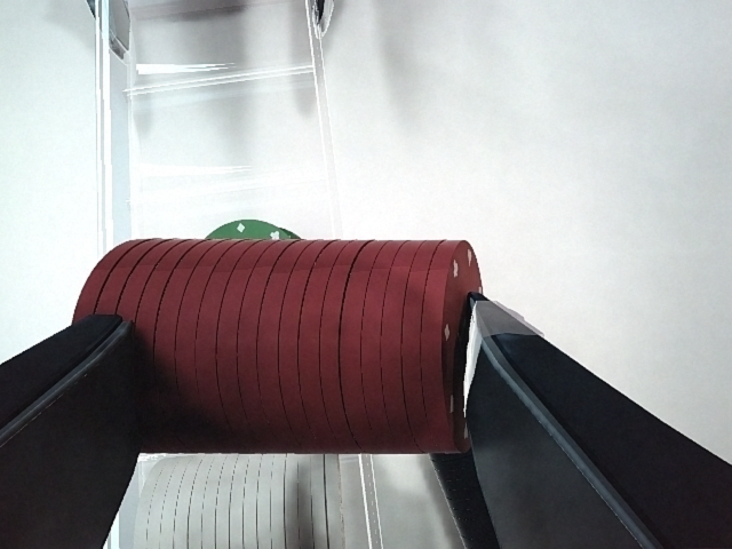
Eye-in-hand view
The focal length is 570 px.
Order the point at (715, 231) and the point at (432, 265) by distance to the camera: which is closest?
the point at (432, 265)
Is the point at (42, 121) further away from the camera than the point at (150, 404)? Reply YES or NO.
YES
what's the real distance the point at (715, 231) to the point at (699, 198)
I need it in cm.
about 1.6 cm
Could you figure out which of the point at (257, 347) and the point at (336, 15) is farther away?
the point at (336, 15)
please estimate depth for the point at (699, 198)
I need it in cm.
about 25.1 cm
